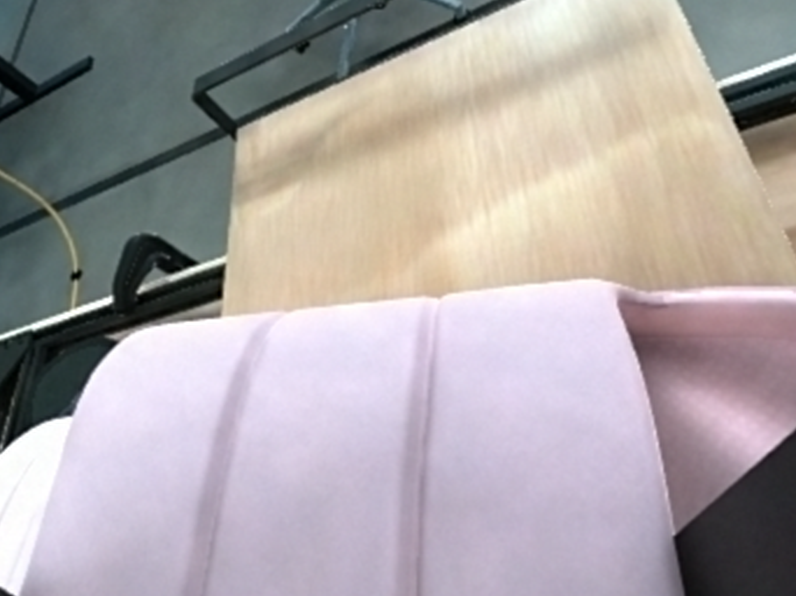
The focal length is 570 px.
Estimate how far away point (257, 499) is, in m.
0.065
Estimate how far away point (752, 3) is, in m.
1.286
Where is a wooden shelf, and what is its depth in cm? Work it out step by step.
Pixel: (468, 122)
Endpoints: (226, 255), (711, 74)
Size in the image = √((711 − 226)² + (255 − 74)²) = 518 px
True size ≈ 19.5 cm
Distance from the camera = focal length × true size ÷ size in the image = 570 × 19.5 ÷ 518 = 21.5 cm
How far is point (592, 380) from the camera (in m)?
0.062
